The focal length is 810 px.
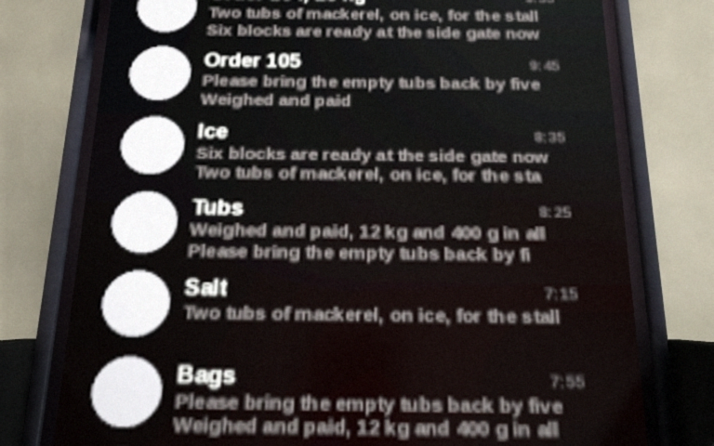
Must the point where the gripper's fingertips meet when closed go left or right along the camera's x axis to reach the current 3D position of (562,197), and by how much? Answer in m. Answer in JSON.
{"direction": "right", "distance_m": 0.026}

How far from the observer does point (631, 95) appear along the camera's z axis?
10.3 centimetres

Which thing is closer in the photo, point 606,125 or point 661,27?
point 606,125

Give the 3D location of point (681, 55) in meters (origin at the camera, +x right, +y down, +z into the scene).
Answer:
(0.076, -0.039, 0.188)

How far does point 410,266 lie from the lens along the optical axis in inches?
3.78

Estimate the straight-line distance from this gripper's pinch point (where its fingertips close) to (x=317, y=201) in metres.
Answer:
0.02

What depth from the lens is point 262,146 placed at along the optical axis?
0.331 ft

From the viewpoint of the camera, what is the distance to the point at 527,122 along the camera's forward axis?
102 millimetres

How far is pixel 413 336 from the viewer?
9.3 centimetres

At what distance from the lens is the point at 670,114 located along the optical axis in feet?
0.60

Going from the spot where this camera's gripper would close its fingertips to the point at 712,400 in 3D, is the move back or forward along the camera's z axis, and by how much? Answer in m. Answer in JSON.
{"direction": "back", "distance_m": 0.017}

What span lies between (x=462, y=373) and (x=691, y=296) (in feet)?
0.31

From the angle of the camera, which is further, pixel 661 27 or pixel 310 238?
pixel 661 27

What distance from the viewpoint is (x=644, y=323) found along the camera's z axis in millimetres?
94

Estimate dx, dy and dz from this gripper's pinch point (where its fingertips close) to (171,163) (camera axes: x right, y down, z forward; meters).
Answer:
(-0.022, -0.028, 0.002)

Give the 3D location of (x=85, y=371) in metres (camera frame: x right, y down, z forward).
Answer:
(-0.031, 0.017, 0.092)

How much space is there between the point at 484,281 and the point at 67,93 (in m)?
0.12

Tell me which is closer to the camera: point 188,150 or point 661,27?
point 188,150

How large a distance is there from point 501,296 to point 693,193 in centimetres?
9.9

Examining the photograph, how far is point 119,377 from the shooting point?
0.300ft

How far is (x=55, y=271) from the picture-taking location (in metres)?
0.10

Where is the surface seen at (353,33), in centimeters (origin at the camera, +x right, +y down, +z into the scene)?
(0.0, -2.5, 10.6)

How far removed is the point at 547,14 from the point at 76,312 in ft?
0.23

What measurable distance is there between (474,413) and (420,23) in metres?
0.05
